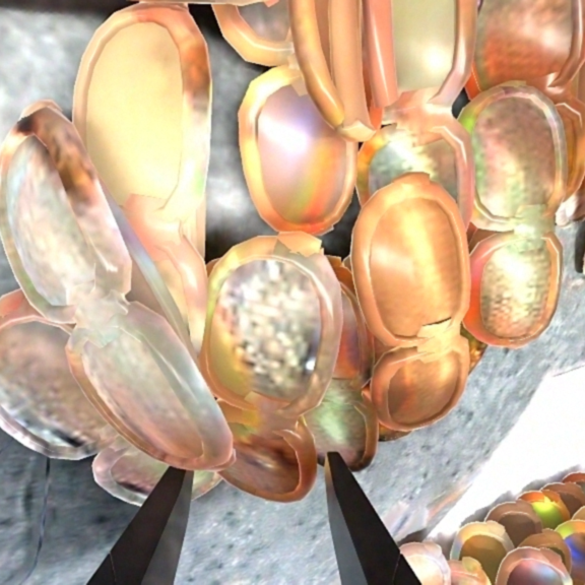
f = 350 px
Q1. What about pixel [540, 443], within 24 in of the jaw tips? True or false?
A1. true

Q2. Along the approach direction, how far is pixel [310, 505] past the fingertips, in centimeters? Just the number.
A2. 3.2

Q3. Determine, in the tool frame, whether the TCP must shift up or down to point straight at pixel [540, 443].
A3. down

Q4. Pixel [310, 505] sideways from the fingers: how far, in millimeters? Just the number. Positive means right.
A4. +26

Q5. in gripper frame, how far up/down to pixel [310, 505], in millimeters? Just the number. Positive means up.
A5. -87

